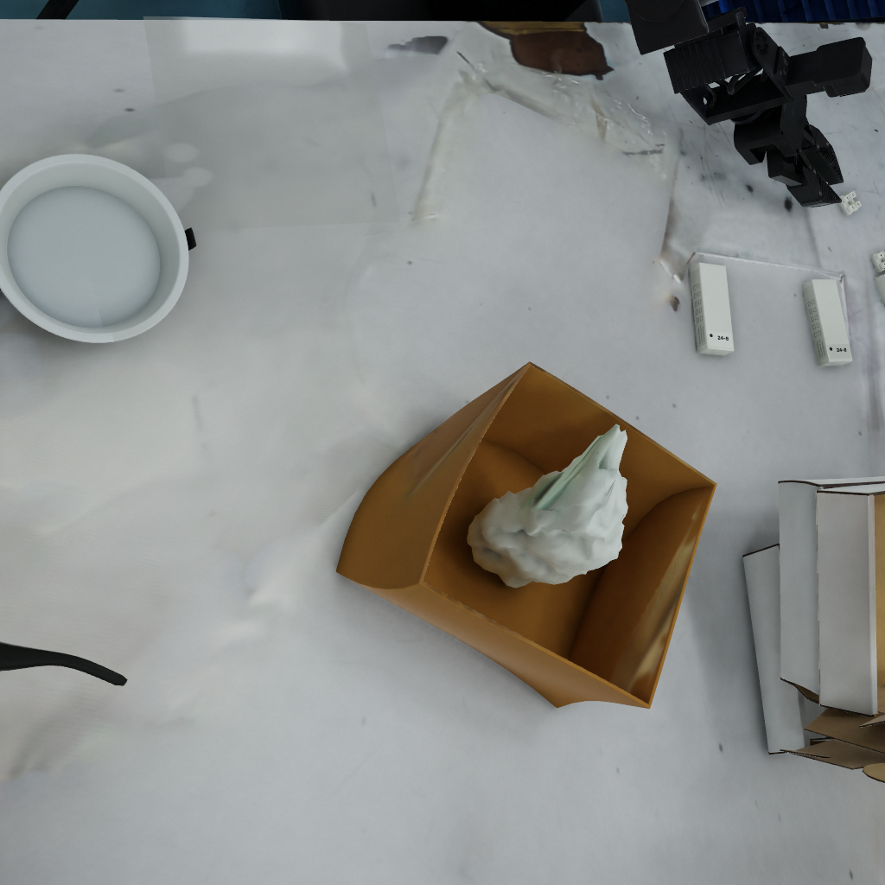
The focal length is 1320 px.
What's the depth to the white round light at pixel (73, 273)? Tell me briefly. Approximately 108.7 centimeters.
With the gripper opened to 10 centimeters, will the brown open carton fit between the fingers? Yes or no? no
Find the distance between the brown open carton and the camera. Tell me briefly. Around 113.2 centimeters.
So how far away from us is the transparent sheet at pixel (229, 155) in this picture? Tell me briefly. Roughly 119.8 centimeters from the viewpoint.
